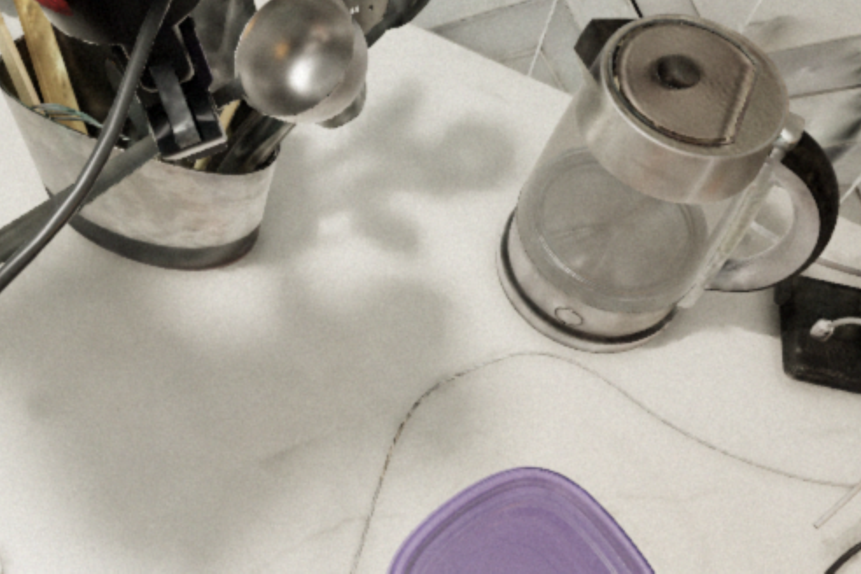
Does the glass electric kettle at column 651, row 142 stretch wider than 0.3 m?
No.

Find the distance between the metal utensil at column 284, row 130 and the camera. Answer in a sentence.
The range from the camera to the metal utensil at column 284, row 130 is 0.654 m.

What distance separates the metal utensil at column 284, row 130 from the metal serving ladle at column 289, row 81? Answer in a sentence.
Measured in 3D, the distance from the metal utensil at column 284, row 130 to the metal serving ladle at column 289, row 81 is 0.134 m.

